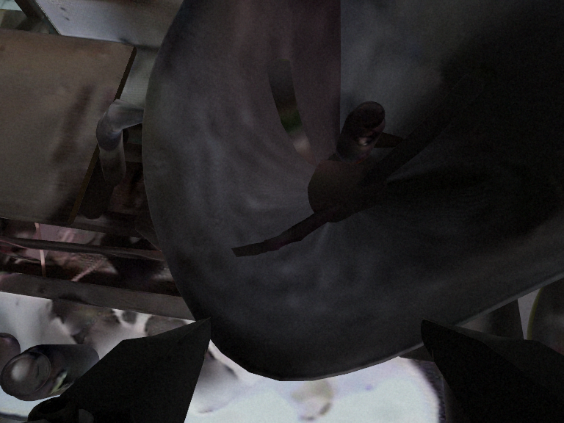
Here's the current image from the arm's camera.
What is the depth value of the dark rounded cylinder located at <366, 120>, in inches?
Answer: 10.0 inches
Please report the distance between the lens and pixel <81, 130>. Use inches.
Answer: 10.6 inches
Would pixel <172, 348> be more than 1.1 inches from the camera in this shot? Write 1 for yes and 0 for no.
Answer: 1
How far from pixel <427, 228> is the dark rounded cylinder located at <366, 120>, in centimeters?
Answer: 9.5 centimeters
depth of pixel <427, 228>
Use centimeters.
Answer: 27.2 centimeters
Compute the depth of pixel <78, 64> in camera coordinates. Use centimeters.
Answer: 29.2 centimeters
